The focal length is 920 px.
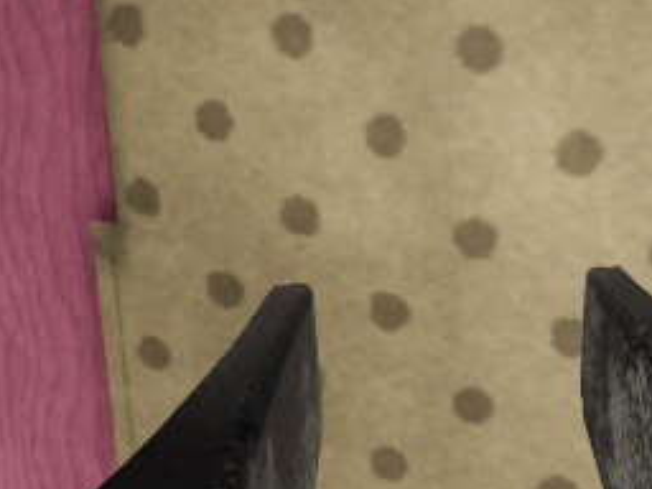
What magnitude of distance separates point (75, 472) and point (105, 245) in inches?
2.75

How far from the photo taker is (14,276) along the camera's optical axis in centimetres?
22.4

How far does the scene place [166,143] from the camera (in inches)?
7.48

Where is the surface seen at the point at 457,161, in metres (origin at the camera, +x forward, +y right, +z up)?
(0.166, 0.024, 0.015)

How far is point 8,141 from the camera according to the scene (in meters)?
0.21

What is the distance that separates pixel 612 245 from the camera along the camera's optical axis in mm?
163

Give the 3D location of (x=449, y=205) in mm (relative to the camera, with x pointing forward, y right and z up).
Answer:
(169, 23, 7)

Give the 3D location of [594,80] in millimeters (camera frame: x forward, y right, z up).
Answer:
(153, 46, 28)

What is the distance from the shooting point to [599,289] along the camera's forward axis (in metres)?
0.10

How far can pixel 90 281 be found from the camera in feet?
0.71

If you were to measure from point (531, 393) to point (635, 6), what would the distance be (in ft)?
0.25

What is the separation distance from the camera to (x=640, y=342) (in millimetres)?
85

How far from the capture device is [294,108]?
0.17m

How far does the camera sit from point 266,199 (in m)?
0.18

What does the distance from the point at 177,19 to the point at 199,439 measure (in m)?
0.12
